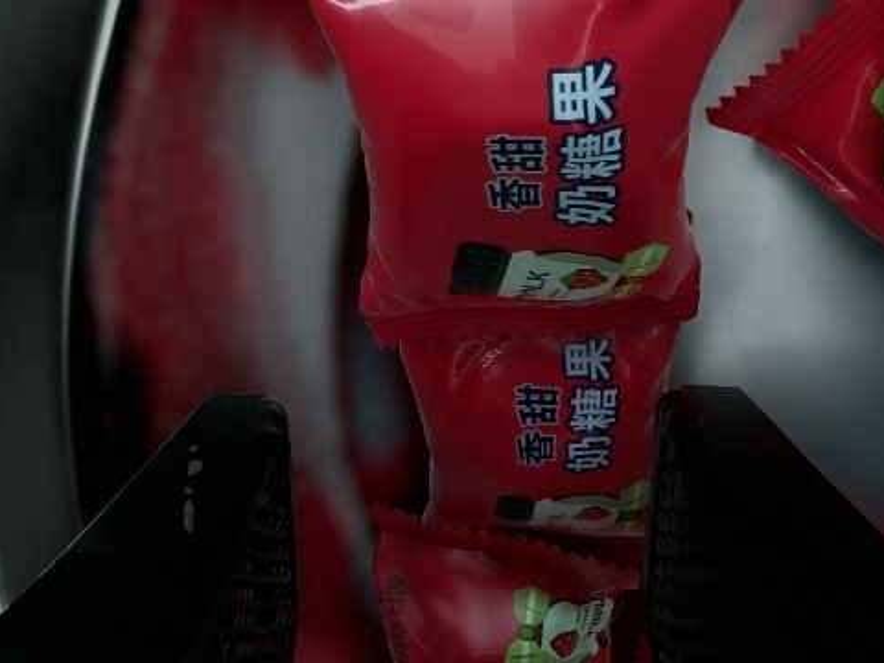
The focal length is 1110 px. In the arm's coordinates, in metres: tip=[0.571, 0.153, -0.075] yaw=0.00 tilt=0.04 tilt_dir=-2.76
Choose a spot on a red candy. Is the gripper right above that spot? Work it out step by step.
Red candy: at (441, 610)
Spot straight below the gripper: (480, 385)
Gap right in the image ≈ -0.004 m
Gap up in the image ≈ -0.027 m
Image right, in the arm's axes = (cos(yaw), sin(yaw)) = (cos(0.00), sin(0.00)) = (1.000, 0.000)
Image up, in the arm's axes = (-sin(yaw), cos(yaw)) = (0.000, 1.000)
Move = gap right × image right + gap up × image up = -0.004 × (1.000, 0.000) + (-0.027) × (0.000, 1.000) = (-0.004, -0.027) m
Target = tip + move = (0.571, 0.153) + (-0.004, -0.027) = (0.567, 0.126) m
Length of the move = √((-0.004)² + (-0.027)²) = 0.027 m
Lined up (within 0.02 m)? 0.027 ≥ 0.02, so no
